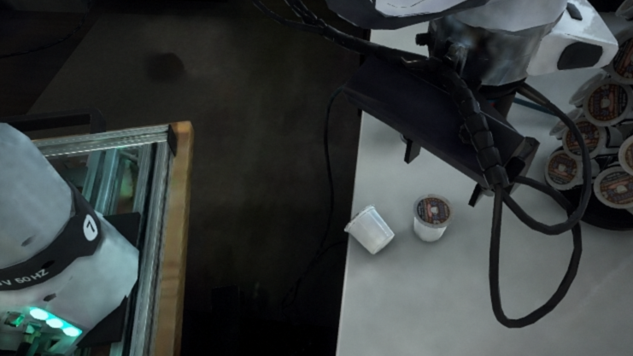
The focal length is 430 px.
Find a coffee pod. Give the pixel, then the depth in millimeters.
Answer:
(426, 218), 528 millimeters

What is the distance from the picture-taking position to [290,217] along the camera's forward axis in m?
1.615

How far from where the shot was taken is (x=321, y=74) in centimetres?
210.0

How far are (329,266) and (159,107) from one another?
44.41 inches

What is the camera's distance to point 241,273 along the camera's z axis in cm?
148.6

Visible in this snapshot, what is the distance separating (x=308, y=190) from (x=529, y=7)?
1.429 metres

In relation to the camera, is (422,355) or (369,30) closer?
(422,355)

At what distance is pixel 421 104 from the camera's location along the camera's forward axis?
0.313 metres

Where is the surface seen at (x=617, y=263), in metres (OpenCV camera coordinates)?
(0.366, 0.104, 0.531)

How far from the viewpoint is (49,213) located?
39.1 cm

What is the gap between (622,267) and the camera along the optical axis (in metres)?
0.527

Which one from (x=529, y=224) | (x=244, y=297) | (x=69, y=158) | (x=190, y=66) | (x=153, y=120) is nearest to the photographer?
(x=529, y=224)

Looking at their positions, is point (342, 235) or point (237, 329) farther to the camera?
point (342, 235)

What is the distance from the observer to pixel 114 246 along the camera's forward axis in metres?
0.492

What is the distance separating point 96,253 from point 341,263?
43.30 inches

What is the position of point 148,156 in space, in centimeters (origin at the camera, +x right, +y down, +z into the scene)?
(-25.3, -3.2, 65.2)

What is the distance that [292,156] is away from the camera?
5.886 ft

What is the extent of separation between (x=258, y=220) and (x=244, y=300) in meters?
0.324
